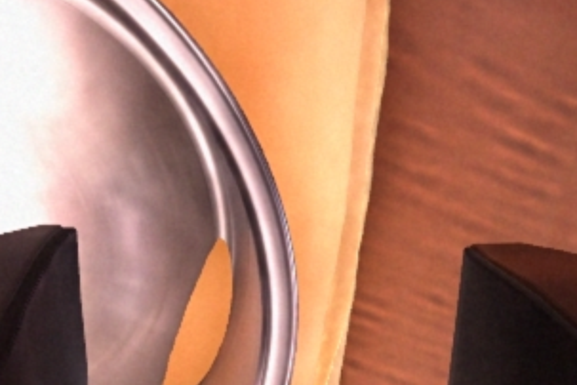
Input: So if I just push forward from here, do I pass within 2 cm of the spot at (576, 189)? Yes or no?
Output: no
Input: from the fingertips, is the spot at (497, 136) under 4 cm away
Yes or no?
Output: no
Input: Please say distance from gripper finger tip until the spot at (332, 241). Answer in cm.
Output: 3.8
Input: What's the remaining forward stroke to the spot at (576, 189)? Answer in cm.
Output: 4.2
